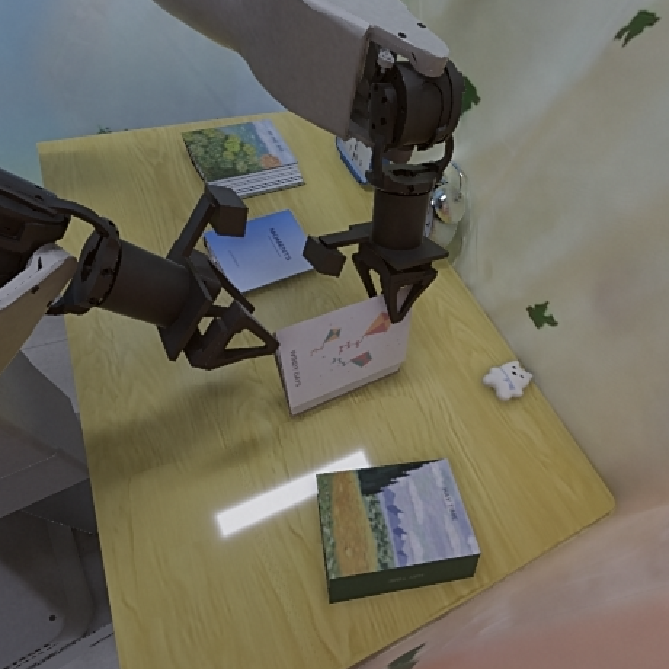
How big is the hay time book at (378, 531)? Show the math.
Actual size ~ 17.5 cm
Endpoints: (321, 538), (469, 521)
Apparent size = sqrt((469 - 321)**2 + (538 - 521)**2) = 149 px
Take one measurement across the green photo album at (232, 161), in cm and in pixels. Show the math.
Actual size ~ 18.1 cm
Endpoints: (196, 168), (291, 152)
Apparent size = sqrt((291 - 196)**2 + (168 - 152)**2) = 96 px
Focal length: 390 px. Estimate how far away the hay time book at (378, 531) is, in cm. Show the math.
Distance = focal length * actual size / apparent size = 390 * 17.5 / 149 = 45.8 cm
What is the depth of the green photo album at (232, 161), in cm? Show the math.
Distance = focal length * actual size / apparent size = 390 * 18.1 / 96 = 73.5 cm
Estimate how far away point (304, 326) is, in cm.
42.1
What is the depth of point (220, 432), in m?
0.508
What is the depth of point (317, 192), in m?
0.759
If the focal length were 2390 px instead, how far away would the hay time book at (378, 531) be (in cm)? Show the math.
Distance = focal length * actual size / apparent size = 2390 * 17.5 / 149 = 280.7 cm
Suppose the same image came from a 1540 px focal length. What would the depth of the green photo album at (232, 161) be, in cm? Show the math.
Distance = focal length * actual size / apparent size = 1540 * 18.1 / 96 = 290.4 cm
